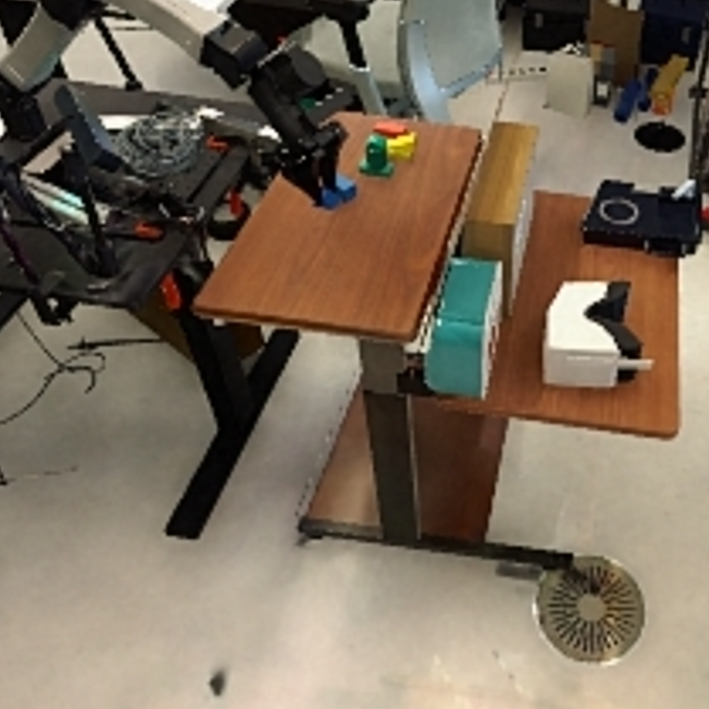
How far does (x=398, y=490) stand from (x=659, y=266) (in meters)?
0.675

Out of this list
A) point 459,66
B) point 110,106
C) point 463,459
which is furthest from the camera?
point 459,66

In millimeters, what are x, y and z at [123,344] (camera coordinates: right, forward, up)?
(-576, 2303, 44)

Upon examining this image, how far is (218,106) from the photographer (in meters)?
1.710

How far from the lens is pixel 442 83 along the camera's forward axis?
6.628ft

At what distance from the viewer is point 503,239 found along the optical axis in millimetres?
1251

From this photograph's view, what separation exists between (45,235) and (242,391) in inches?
25.39

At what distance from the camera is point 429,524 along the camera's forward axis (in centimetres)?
176.0

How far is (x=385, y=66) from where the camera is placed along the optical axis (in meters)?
2.144

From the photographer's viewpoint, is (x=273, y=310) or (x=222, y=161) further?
(x=222, y=161)

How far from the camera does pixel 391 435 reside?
1.462m

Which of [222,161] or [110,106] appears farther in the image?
[110,106]

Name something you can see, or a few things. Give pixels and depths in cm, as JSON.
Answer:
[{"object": "white viewer", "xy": [588, 320], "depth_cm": 123.1}, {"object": "grey chair", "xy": [425, 59], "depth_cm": 196.4}]

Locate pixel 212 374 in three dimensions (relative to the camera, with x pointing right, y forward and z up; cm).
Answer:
(-28.9, 186.8, -3.3)

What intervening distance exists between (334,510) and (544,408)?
2.333 ft

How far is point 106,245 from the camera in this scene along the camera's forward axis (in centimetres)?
126.6

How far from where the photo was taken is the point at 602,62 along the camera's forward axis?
280.5 cm

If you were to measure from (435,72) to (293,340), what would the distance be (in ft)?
2.652
